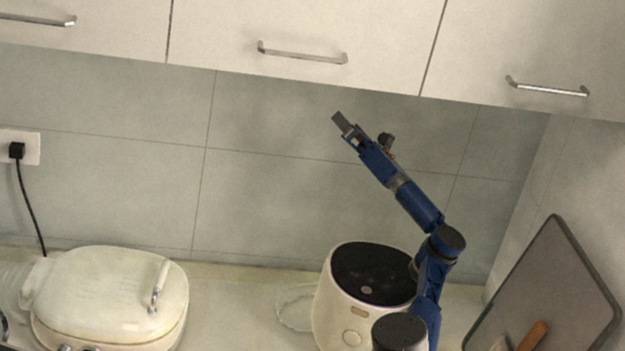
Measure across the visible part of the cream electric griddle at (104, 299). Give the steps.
Actual span ≈ 35.5 cm
Edge pixels: (19, 299), (188, 299)
Apparent span = 188 − 19 = 169 px
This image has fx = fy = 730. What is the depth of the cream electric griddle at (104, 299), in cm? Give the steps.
Distance = focal length × actual span ÷ apparent span = 730 × 35.5 ÷ 169 = 153.3 cm
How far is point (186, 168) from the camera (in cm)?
168.2
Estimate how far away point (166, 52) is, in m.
1.194
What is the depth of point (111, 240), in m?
1.759
